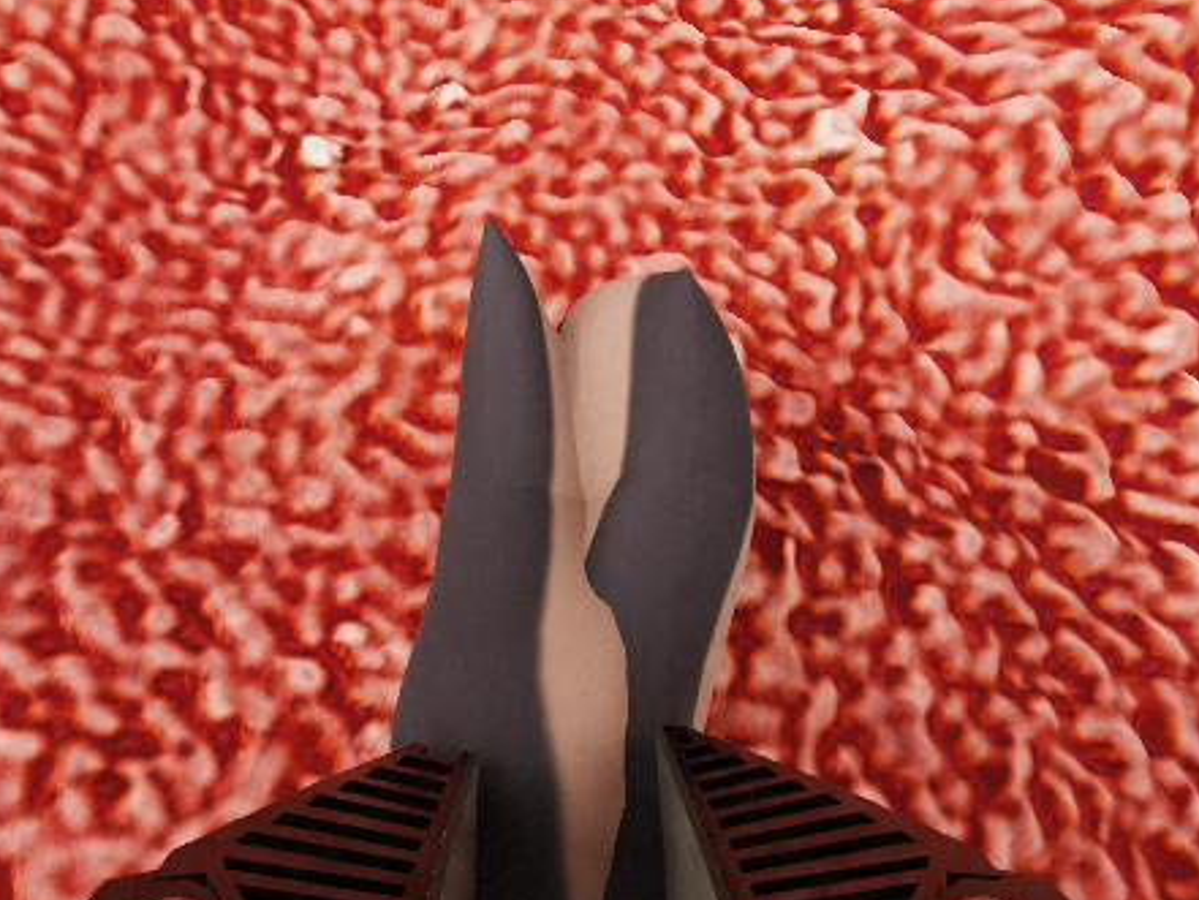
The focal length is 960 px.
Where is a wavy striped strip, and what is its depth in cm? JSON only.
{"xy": [640, 542], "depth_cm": 13.5}
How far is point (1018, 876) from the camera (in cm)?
8.3
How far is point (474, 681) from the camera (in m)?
0.120
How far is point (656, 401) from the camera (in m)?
0.137
